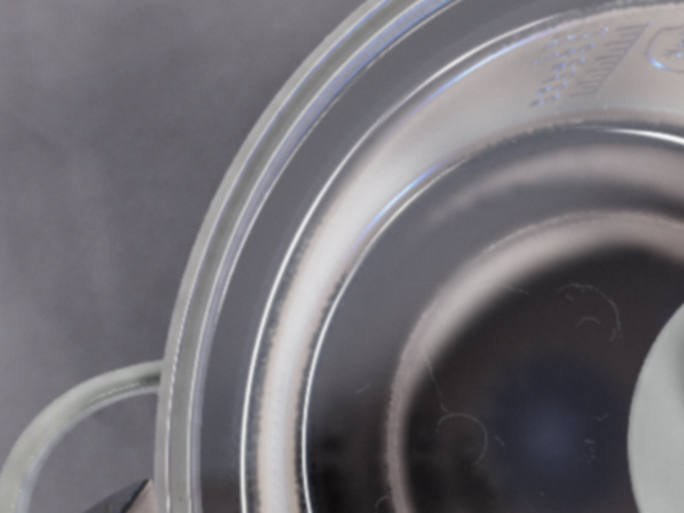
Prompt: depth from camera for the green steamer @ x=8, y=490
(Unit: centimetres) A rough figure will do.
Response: 21

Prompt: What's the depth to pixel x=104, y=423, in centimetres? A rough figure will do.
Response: 33

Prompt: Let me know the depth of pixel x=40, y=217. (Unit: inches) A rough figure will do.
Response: 13

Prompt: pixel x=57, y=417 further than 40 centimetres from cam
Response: No.

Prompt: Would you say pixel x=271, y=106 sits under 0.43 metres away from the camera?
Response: Yes.

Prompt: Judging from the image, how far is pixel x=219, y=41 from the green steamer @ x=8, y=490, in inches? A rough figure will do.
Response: 7

